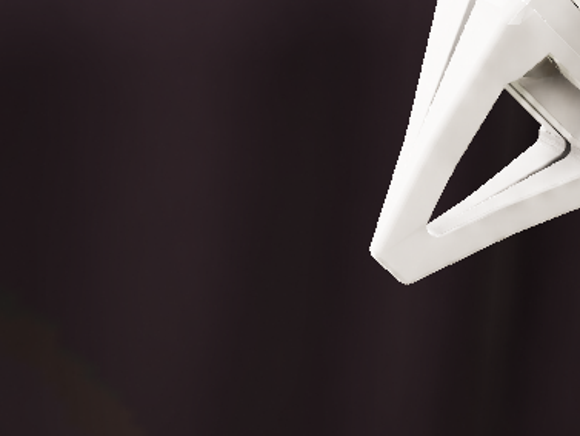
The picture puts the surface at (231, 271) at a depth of 185 centimeters.
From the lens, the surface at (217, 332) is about 188 centimeters away.
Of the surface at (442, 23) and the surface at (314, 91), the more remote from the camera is the surface at (314, 91).
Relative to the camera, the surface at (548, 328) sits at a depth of 192 centimeters.
